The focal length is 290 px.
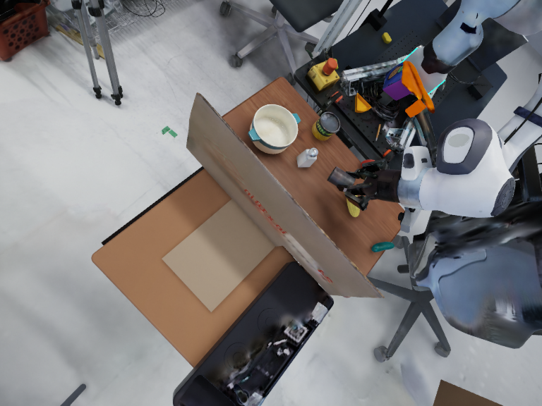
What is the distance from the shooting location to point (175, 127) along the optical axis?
1.540 metres

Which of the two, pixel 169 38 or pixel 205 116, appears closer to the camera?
pixel 205 116

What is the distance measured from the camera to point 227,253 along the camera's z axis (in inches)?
32.73

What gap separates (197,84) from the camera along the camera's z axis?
1648mm

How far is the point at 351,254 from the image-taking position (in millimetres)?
819

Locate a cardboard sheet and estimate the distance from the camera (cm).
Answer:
(252, 221), 87.9 cm

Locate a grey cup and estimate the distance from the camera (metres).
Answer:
(338,177), 0.758 metres

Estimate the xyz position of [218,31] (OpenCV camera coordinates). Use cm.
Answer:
(-32.2, -105.1, 178.5)

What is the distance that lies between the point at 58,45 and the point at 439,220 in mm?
1972

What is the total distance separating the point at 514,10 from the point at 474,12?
0.086m

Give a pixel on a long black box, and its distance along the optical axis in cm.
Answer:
(260,358), 74.5 cm

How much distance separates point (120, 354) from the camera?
121.2 centimetres

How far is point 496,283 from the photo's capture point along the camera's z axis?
94.6cm

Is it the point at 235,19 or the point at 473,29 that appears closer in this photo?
the point at 473,29

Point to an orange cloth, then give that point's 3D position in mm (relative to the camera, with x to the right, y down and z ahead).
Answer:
(420, 92), at (486, -359, 950)

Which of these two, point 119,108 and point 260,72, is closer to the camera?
point 119,108

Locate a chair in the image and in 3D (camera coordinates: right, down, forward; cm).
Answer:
[301, 21], at (14.4, -85.1, 136.6)

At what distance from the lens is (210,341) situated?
763 mm

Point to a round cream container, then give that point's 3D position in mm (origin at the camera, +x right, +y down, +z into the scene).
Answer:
(272,127), at (3, -216, 839)

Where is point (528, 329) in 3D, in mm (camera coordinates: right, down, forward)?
(779, 384, 884)

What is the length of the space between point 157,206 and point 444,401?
1795 millimetres

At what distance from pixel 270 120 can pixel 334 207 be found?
1.023 ft

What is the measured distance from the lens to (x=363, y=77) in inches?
39.85
